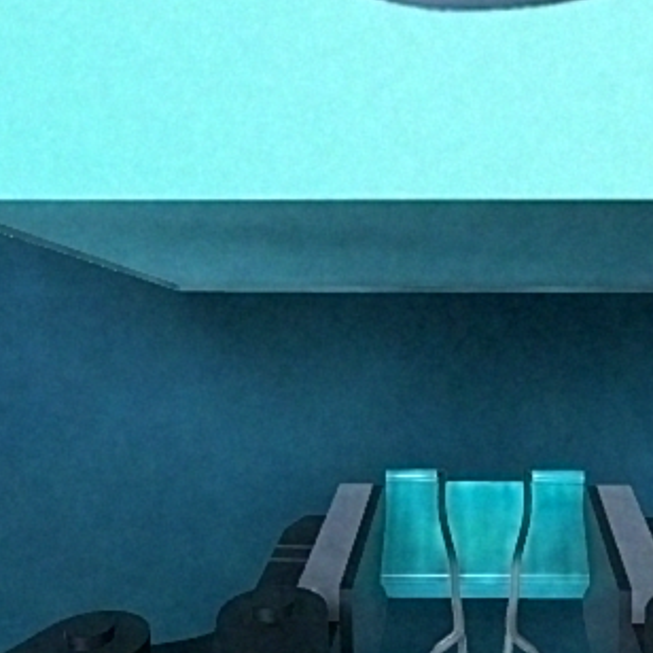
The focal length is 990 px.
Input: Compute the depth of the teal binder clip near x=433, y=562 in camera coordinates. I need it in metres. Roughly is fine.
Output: approximately 0.15 meters
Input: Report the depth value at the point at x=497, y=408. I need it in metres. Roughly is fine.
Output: approximately 0.18 meters
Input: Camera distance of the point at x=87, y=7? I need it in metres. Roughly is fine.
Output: approximately 0.11 meters
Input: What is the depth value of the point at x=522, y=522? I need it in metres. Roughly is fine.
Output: approximately 0.15 meters
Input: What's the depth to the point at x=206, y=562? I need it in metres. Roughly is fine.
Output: approximately 0.19 meters
